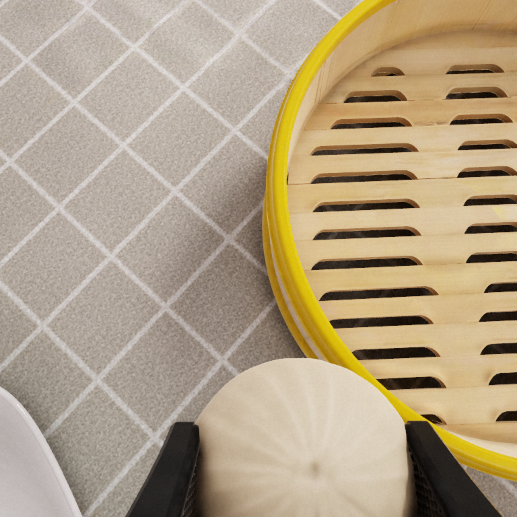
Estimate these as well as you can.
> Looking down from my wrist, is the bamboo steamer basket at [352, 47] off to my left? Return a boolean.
false
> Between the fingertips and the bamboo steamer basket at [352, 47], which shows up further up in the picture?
the bamboo steamer basket at [352, 47]
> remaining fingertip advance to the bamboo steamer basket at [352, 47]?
15.8 cm
